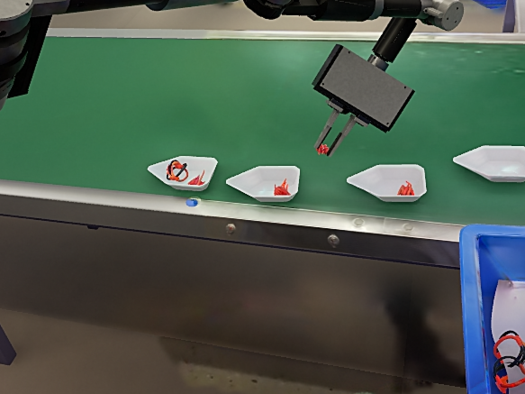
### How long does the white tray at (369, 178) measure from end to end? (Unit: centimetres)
12.9

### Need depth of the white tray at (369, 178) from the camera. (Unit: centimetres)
112.9

